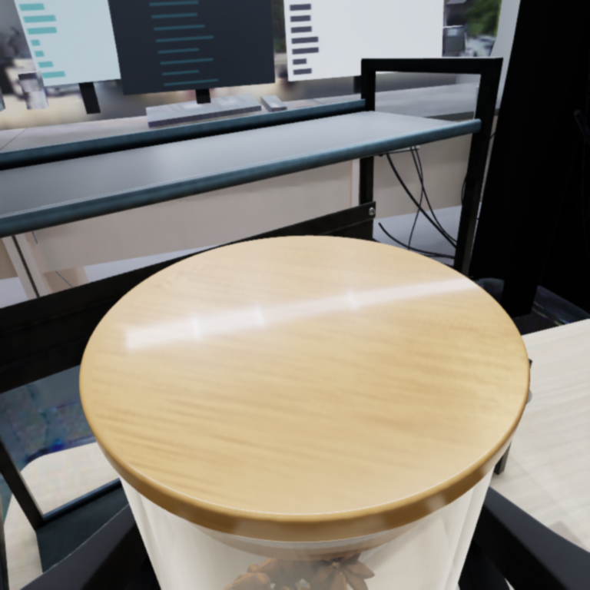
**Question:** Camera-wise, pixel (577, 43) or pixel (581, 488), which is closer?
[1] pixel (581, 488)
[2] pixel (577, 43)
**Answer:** 1

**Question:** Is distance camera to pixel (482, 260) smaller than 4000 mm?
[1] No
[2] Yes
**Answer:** 2

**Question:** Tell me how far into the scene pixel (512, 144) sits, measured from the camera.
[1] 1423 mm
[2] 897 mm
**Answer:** 1

